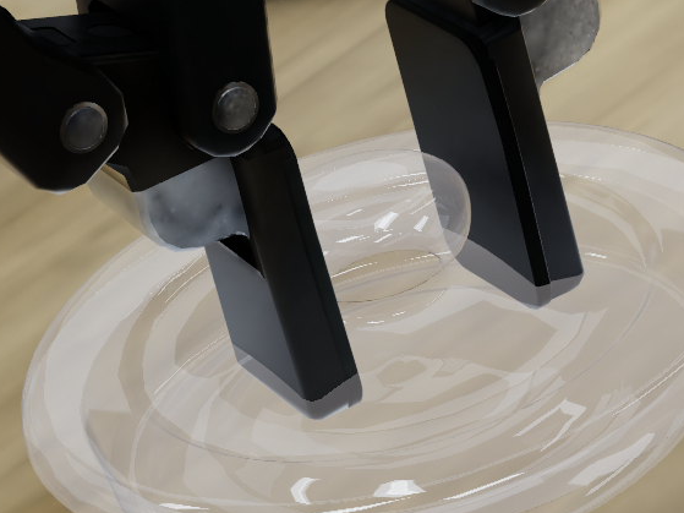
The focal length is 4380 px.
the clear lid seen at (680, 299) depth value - 508 mm.
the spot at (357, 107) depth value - 671 mm.
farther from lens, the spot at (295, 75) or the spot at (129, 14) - The spot at (295, 75).
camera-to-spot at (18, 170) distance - 475 mm.
